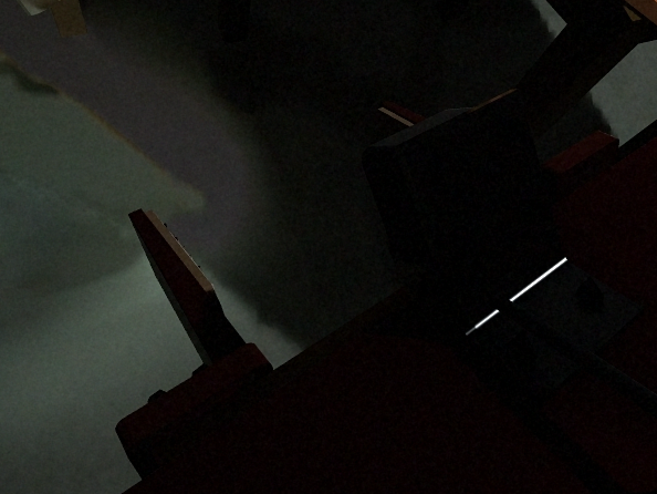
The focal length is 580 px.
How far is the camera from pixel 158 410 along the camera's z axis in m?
0.103

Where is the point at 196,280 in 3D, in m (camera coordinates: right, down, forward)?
(-0.029, 0.007, 0.136)

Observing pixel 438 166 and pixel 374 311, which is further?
pixel 374 311

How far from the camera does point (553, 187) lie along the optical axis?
0.137m

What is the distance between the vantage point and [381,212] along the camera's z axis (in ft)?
0.349

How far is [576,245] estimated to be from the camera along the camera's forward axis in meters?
0.112

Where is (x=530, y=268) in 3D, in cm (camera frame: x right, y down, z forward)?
(3.7, 0.4, 10.3)

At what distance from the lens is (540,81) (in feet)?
1.815

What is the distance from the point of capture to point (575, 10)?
19.11 inches

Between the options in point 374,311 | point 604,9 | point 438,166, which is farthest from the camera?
point 604,9

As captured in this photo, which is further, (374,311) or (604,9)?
(604,9)

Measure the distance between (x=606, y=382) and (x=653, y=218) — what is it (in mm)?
53

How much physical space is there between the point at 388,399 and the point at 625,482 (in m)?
0.036

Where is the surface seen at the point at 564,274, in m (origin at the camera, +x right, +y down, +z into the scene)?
(0.044, 0.005, 0.104)

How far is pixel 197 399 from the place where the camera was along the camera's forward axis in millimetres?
103

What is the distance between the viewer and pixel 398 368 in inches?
3.85

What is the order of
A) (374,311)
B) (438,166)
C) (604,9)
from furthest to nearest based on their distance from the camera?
(604,9)
(374,311)
(438,166)

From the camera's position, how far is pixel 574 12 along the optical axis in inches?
19.20

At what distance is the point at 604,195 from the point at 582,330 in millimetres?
42

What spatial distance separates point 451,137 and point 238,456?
0.192 feet

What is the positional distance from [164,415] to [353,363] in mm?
32
